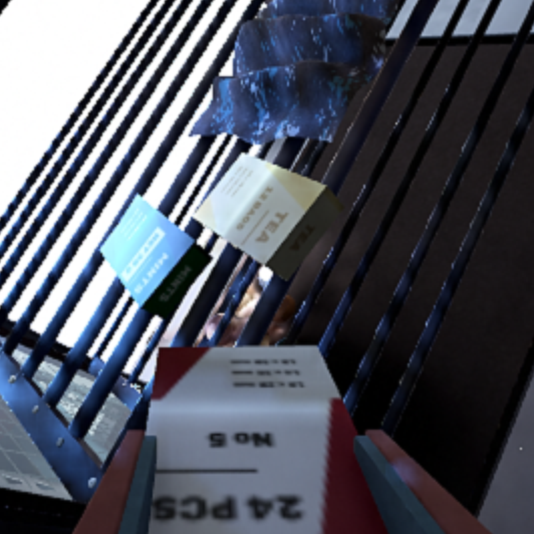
Q1. The wavy cloth — depth?
[A] 200 mm [B] 355 mm
A1. B

Q2. width of the tea box located at [270, 221]?
[A] 112 mm [B] 57 mm
A2. B

Q3. I'd like to know the distance between the tea box located at [270, 221] and the wavy cloth located at [328, 41].
[A] 147 mm [B] 43 mm [C] 80 mm
A3. A

